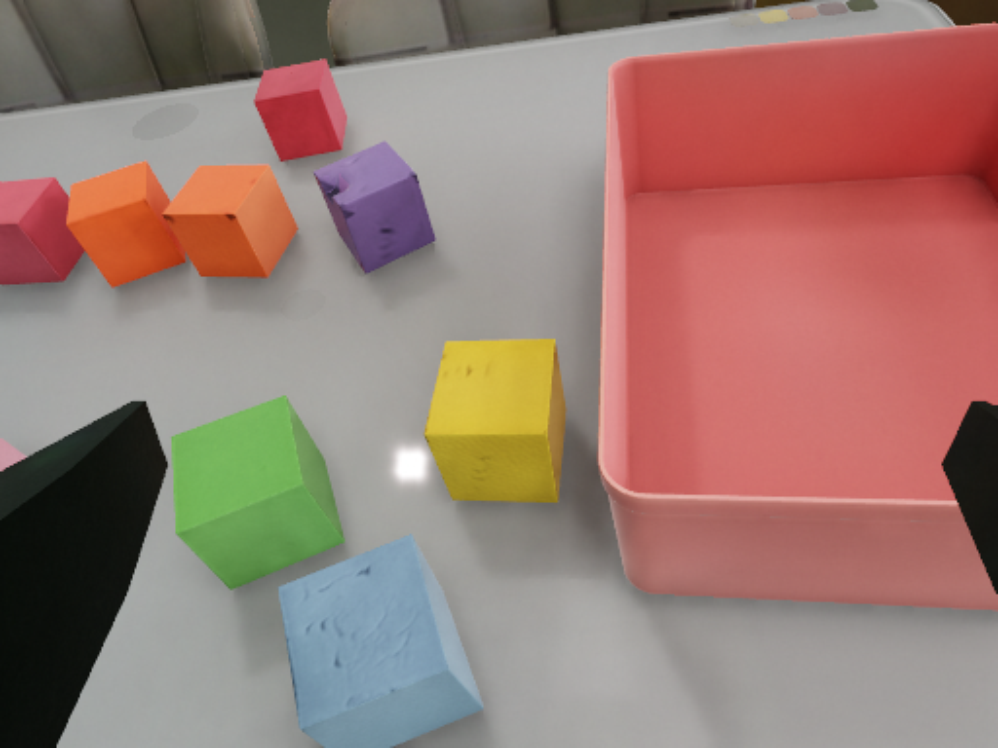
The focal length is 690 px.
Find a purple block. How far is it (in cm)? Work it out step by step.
Location: (365, 184)
Edge pixels: (356, 154), (400, 256)
Apparent span = sqrt((400 - 356)^2 + (256 - 154)^2) = 111 px
Actual span: about 7.9 cm
Depth = focal length * actual span / apparent span = 690 * 7.9 / 111 = 49.1 cm
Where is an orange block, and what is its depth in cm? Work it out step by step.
Location: (230, 215)
Edge pixels: (167, 222), (295, 222)
Apparent span = 295 - 167 = 128 px
Actual span: about 9.2 cm
Depth = focal length * actual span / apparent span = 690 * 9.2 / 128 = 49.6 cm
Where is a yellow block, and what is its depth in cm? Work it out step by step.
Location: (486, 454)
Edge pixels: (495, 341), (495, 500)
Apparent span = 500 - 341 = 159 px
Actual span: about 8.3 cm
Depth = focal length * actual span / apparent span = 690 * 8.3 / 159 = 36.0 cm
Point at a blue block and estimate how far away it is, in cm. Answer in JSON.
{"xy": [400, 647], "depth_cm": 26.1}
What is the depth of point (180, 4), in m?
0.90
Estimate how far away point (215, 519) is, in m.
0.31
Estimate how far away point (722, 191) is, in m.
0.50
